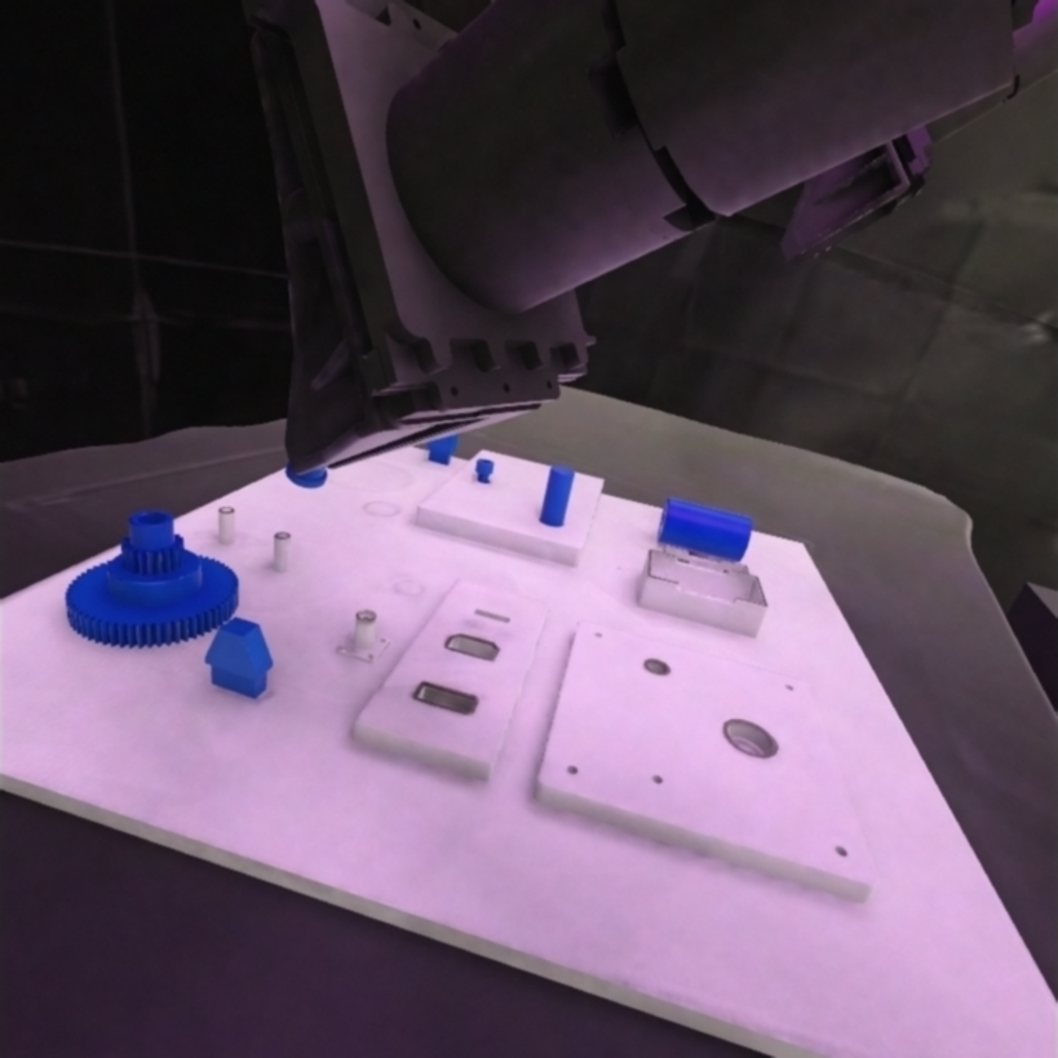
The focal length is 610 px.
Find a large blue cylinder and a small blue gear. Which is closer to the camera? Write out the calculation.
Large blue cylinder: pixel (721, 537), depth ≈ 41.2 cm
Small blue gear: pixel (153, 532), depth ≈ 24.1 cm
Depths: 24.1 < 41.2
Closer: small blue gear
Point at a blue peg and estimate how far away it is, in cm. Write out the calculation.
Position in the image: (561, 489)
Opposite edges: (550, 525), (563, 467)
Size in the image = √((563 − 550)² + (525 − 467)²) = 59 px
Actual size ≈ 3.8 cm
Depth = focal length × actual size ÷ size in the image = 610 × 3.8 ÷ 59 = 39.3 cm
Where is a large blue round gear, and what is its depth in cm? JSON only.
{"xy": [150, 613], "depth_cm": 24.0}
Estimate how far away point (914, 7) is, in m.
0.083
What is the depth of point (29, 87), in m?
0.687
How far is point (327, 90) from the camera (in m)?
0.126
